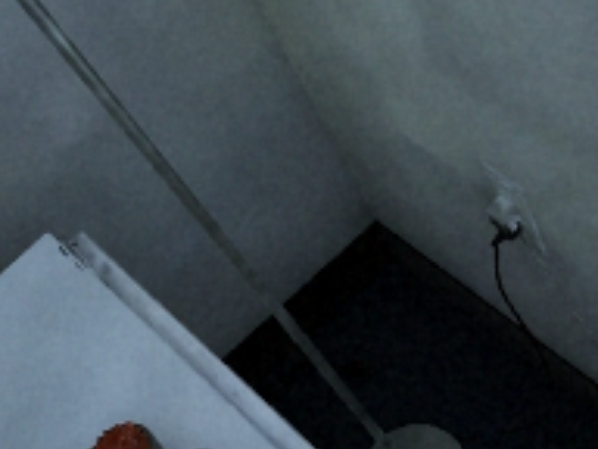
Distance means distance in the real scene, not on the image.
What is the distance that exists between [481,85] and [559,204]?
157 millimetres

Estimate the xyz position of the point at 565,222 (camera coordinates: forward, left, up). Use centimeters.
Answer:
(130.2, -27.9, 0.2)

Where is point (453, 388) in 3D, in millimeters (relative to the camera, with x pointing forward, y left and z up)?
(1832, -228, -241)

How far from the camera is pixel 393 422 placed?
1835 mm

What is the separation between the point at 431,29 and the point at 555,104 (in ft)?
0.545

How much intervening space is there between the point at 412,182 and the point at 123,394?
2.001ft

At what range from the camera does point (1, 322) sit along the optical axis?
127.6 centimetres

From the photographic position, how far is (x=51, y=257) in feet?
4.281

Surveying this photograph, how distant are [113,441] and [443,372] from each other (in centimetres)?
89.2

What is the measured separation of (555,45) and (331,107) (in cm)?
68.2

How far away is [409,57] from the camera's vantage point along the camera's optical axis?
1.317m

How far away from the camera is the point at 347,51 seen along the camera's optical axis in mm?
1465

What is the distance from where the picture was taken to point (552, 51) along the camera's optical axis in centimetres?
103.9

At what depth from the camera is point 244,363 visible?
192.5cm

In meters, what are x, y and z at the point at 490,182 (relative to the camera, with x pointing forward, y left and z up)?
(1.382, -0.212, 0.046)

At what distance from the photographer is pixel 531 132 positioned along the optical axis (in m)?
1.201

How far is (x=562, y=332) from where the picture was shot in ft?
5.233
